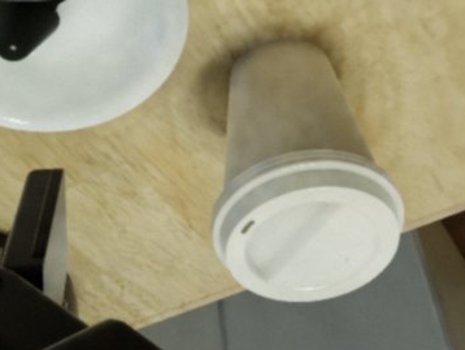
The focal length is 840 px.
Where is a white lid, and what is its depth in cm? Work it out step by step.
Pixel: (307, 227)
Opposite edges: (210, 225), (402, 225)
Size in the image = 402 − 210 = 192 px
True size ≈ 8.6 cm
Distance from the camera = focal length × true size / size in the image = 840 × 8.6 / 192 = 37.6 cm
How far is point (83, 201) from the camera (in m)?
0.542
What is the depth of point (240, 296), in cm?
158.4
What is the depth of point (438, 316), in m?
1.380
